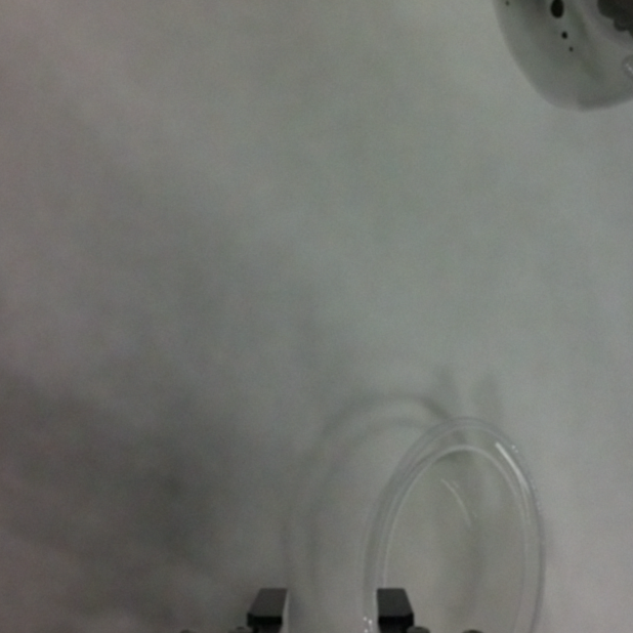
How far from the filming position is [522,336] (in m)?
0.268

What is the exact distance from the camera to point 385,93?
222mm

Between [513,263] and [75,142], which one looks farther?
[513,263]

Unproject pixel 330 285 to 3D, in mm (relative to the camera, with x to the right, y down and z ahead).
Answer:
(4, -9, 195)

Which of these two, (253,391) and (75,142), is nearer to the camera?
(75,142)

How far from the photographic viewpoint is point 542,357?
0.277 metres

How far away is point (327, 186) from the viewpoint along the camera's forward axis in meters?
0.198

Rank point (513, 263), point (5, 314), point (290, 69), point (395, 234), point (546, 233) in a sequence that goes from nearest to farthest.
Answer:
point (5, 314) < point (290, 69) < point (395, 234) < point (513, 263) < point (546, 233)

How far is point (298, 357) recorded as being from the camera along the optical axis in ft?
0.603

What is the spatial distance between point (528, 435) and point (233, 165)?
16.5 centimetres

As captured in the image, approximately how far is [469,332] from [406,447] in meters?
0.055

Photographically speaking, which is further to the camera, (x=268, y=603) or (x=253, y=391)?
(x=253, y=391)

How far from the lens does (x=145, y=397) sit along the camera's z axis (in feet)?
0.498

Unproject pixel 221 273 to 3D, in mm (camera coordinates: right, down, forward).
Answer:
(-24, -11, 169)

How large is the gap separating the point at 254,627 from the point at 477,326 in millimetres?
150

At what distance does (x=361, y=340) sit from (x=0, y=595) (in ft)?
0.377

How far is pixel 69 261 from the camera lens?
14.3 centimetres

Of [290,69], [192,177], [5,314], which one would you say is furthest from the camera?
[290,69]

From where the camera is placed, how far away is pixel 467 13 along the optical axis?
0.262 metres

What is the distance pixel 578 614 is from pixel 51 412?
24.5cm

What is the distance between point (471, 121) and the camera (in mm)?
257

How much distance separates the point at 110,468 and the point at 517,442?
0.557 feet

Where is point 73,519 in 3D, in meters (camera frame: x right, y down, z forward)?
(-0.051, 0.042, 0.138)
